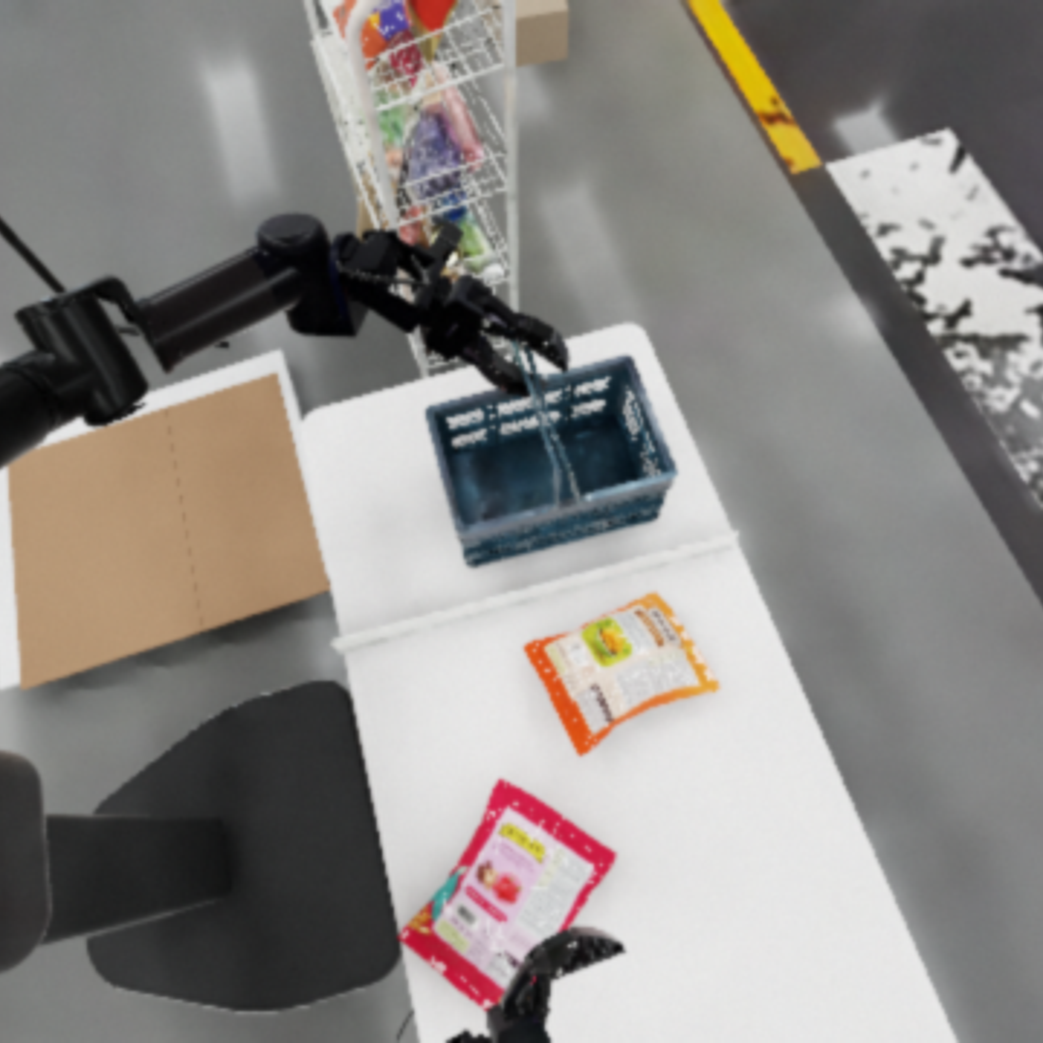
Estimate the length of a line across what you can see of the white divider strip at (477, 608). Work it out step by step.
Physical span ≈ 59.6 cm
Edges: (336, 647), (732, 540)
Span in pixels = √((732 − 336)² + (647 − 540)²) = 410 px
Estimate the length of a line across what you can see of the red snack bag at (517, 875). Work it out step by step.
Physical span ≈ 23.6 cm
Edges: (446, 978), (561, 814)
Span in pixels = √((561 − 446)² + (978 − 814)²) = 200 px
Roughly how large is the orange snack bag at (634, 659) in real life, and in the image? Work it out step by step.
Physical span ≈ 21.5 cm
Edges: (550, 700), (689, 634)
Span in pixels = √((689 − 550)² + (700 − 634)²) = 154 px
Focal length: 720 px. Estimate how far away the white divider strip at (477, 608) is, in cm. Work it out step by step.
Depth = focal length × physical span ÷ span in pixels = 720 × 59.6 ÷ 410 = 104.7 cm
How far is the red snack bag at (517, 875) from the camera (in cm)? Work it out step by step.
Depth = focal length × physical span ÷ span in pixels = 720 × 23.6 ÷ 200 = 85.0 cm
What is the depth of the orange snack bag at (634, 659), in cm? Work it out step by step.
Depth = focal length × physical span ÷ span in pixels = 720 × 21.5 ÷ 154 = 100.5 cm
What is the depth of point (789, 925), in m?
0.880
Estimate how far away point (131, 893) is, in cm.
104.0
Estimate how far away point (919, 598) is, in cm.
173.9
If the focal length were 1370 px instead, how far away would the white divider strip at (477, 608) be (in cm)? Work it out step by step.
Depth = focal length × physical span ÷ span in pixels = 1370 × 59.6 ÷ 410 = 199.2 cm
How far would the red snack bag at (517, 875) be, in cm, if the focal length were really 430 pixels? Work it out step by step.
Depth = focal length × physical span ÷ span in pixels = 430 × 23.6 ÷ 200 = 50.7 cm
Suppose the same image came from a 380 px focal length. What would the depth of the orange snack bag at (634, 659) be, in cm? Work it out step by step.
Depth = focal length × physical span ÷ span in pixels = 380 × 21.5 ÷ 154 = 53.1 cm
